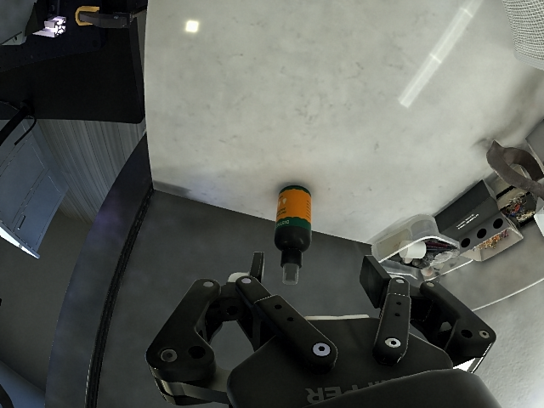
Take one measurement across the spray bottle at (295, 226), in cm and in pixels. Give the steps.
True size ≈ 4.2 cm
Endpoints: (275, 226), (310, 226)
Apparent size = 310 - 275 = 35 px
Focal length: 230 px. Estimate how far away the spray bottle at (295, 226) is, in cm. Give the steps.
Depth = focal length · true size / apparent size = 230 · 4.2 / 35 = 27.6 cm
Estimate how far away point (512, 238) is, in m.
0.267
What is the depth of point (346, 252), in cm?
43.1
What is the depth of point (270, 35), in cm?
15.7
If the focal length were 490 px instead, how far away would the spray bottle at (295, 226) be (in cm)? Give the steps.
Depth = focal length · true size / apparent size = 490 · 4.2 / 35 = 58.8 cm
